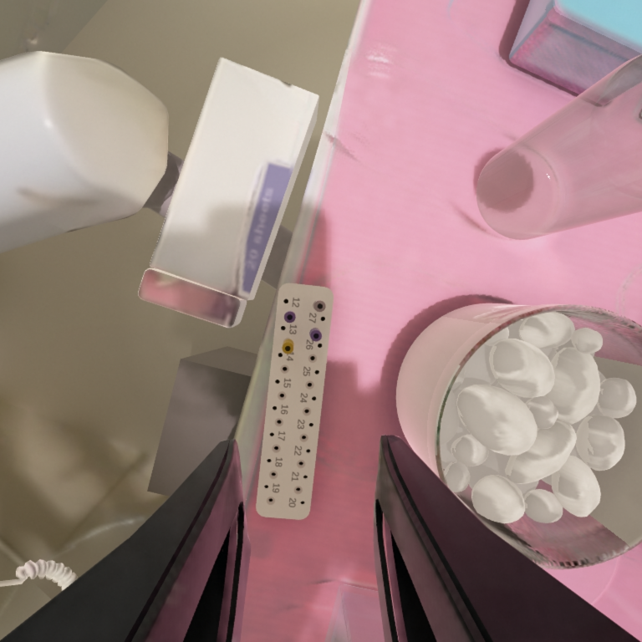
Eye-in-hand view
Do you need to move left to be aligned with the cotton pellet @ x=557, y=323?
No
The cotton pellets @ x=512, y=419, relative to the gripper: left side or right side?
Right
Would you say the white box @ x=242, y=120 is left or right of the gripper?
Left
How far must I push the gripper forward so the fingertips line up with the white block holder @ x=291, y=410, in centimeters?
Roughly 5.5 centimeters
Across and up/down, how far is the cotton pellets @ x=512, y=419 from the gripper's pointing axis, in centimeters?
6.0 centimeters right and 1.8 centimeters down
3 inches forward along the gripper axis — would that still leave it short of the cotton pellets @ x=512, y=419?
No
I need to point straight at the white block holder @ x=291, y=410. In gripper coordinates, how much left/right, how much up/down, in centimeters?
0.5 centimeters left and 3.0 centimeters down
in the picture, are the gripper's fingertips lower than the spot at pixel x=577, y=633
No
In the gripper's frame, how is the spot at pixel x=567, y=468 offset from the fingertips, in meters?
0.082 meters right, 0.038 meters down and 0.034 meters forward
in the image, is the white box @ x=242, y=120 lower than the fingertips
No
